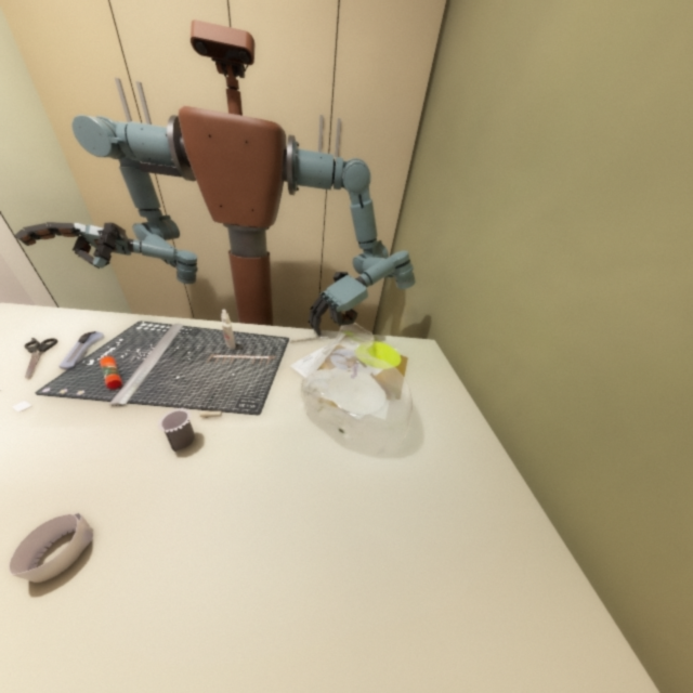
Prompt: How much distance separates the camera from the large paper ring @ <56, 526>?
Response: 12.5 inches

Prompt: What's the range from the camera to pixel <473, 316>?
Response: 27.0 inches

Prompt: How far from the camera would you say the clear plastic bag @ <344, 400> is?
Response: 18.8 inches

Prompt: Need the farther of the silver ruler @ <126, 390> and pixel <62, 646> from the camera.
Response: the silver ruler @ <126, 390>

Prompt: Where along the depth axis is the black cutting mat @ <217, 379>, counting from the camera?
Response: 23.0 inches

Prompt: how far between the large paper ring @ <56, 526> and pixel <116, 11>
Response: 65.7 inches

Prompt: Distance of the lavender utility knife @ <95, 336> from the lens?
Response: 25.2 inches

